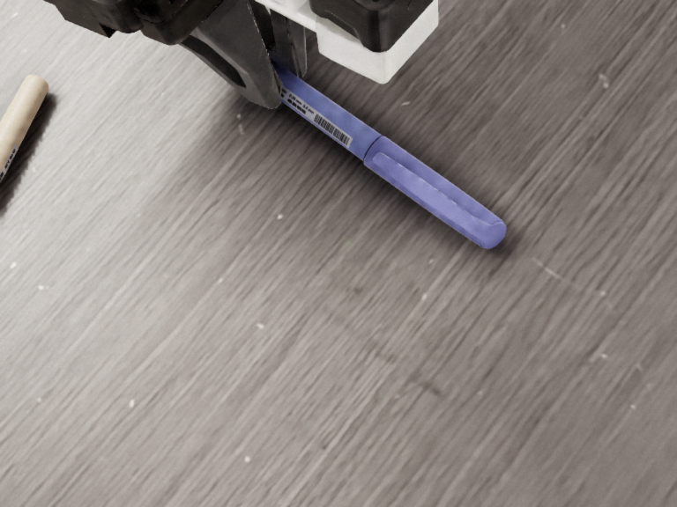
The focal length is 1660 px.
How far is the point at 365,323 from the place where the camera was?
60.0 centimetres

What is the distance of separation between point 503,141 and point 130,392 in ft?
0.552

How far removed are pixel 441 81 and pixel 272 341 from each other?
0.123m

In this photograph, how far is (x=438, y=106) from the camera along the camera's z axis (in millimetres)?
634

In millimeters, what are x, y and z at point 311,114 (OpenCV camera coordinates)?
(-10, -52, 620)

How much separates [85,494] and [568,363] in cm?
17.6

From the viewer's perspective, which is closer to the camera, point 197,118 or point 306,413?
point 306,413

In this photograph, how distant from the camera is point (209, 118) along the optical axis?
637 millimetres

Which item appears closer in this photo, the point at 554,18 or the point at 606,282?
the point at 606,282

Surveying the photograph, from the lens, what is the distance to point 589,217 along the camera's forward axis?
61.2 centimetres

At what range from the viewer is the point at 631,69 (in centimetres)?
63.6

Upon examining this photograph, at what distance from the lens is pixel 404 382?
0.590 meters

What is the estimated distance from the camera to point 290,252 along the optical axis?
24.12 inches

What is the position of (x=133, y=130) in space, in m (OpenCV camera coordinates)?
(-0.079, -0.047, 0.636)

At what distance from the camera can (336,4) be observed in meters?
0.501

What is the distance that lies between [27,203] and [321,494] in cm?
16.0

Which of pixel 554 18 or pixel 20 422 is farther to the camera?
pixel 554 18

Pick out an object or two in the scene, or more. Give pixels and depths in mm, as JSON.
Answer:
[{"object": "tan pen", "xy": [28, 105], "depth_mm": 632}, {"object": "blue pen cap", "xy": [423, 177], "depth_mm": 606}]
